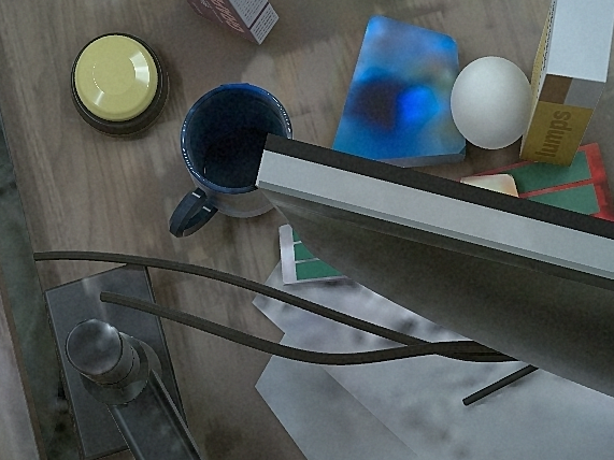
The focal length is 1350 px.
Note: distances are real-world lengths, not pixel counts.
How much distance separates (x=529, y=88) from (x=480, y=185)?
8.3 cm

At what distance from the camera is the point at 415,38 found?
3.440 ft

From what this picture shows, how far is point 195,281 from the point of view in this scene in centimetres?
104.7

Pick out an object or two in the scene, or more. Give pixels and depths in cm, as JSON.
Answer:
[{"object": "dark blue mug", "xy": [232, 166], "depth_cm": 105.8}, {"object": "white ball", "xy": [480, 97], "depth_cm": 98.7}, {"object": "yellow button", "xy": [112, 91], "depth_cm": 104.1}]

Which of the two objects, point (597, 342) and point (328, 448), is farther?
point (328, 448)

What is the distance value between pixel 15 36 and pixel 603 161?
482 mm

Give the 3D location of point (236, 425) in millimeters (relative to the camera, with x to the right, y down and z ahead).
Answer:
(-54, 148, 1024)

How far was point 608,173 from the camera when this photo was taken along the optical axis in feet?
3.457

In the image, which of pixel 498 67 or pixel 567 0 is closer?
pixel 567 0

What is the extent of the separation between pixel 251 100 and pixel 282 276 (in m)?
0.141

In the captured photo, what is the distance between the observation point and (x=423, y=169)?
41.70 inches

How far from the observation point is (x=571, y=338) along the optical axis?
59.2cm

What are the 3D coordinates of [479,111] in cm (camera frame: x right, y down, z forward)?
(12.6, -8.7, 98.8)

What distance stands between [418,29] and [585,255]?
523 millimetres

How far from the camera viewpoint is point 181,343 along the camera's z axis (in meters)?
1.038

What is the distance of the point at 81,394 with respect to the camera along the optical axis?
100.9 centimetres

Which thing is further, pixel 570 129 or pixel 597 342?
pixel 570 129

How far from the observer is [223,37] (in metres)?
1.086
